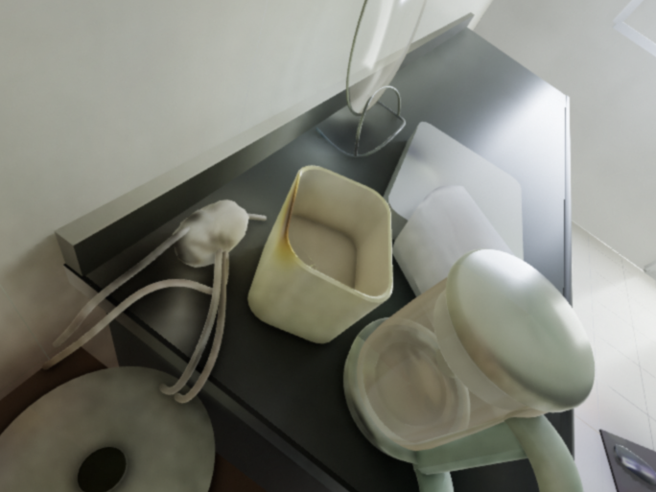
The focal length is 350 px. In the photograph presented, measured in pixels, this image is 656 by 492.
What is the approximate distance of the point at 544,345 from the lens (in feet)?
0.79

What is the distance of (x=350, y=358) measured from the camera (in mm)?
368

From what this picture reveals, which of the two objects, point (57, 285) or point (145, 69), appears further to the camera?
point (57, 285)

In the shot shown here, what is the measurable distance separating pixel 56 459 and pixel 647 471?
204.2 cm

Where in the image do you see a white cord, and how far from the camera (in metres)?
(227, 227), 0.399 metres

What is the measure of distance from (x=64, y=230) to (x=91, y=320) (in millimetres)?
202

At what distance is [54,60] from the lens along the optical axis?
225 mm

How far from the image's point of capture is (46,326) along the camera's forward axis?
39.3cm

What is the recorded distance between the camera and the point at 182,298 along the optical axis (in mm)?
377

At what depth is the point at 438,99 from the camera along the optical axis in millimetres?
978

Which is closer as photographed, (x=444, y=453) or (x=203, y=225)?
(x=444, y=453)

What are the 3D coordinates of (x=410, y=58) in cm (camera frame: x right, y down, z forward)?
(24.0, -54.7, 99.8)

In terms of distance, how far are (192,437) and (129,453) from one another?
5.6cm

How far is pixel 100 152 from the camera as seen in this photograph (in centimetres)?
30.1

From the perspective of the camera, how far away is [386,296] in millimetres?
298

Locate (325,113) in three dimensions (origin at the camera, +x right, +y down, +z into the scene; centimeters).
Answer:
(-0.3, -25.6, 66.9)

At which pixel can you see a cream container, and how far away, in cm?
[343, 219], 42.0 cm

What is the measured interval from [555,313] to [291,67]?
0.44 m

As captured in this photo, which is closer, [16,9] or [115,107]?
[16,9]
